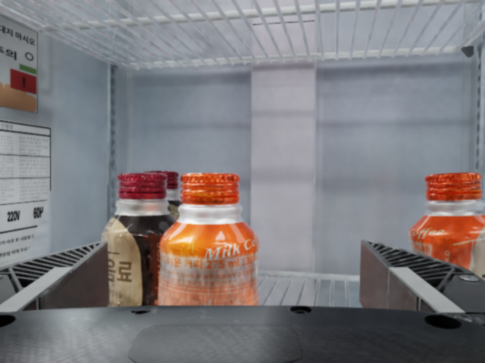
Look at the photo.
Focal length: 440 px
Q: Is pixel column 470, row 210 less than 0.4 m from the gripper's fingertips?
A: Yes
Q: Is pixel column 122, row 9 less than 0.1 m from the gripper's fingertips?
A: No
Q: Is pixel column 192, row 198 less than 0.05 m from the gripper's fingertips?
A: No
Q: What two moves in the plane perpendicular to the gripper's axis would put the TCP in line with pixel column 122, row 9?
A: Left 0.102 m and up 0.166 m
